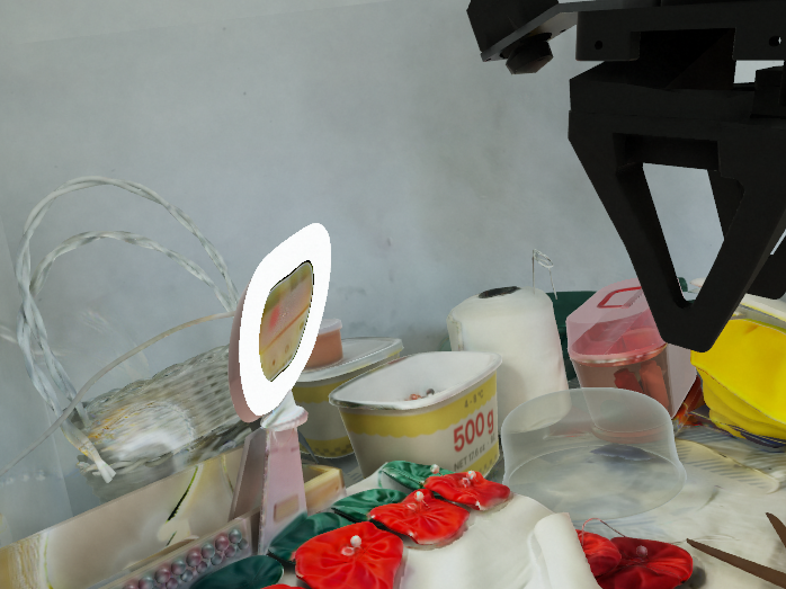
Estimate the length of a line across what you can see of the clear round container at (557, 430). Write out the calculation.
Physical size ~ 12.2 cm
Edges: (504, 456), (676, 451)
Size in pixels = sqrt((676 - 504)**2 + (456 - 451)**2) = 172 px
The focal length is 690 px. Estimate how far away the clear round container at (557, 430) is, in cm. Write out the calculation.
Depth = focal length * physical size / size in pixels = 690 * 12.2 / 172 = 48.9 cm
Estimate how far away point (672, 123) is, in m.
0.181
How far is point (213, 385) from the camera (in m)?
0.545
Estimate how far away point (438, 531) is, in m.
0.407
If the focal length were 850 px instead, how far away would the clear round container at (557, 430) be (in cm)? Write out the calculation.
Depth = focal length * physical size / size in pixels = 850 * 12.2 / 172 = 60.3 cm
